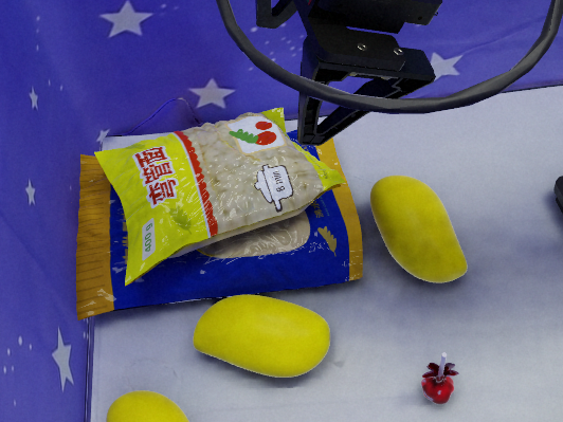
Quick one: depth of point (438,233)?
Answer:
Point (438,233) sits about 27.7 in away.
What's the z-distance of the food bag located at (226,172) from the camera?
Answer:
The food bag located at (226,172) sits about 27.9 in away.
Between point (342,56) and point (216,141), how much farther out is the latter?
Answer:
Looks like 14.2 in.
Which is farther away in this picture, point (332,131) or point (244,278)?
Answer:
Point (244,278) sits farther back.
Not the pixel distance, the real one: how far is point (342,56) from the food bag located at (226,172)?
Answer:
Roughly 13.6 in.
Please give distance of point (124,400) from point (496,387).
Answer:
About 11.9 in apart.
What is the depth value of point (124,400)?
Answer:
Its depth is about 25.3 in.
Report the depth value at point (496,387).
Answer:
That's 26.5 in.
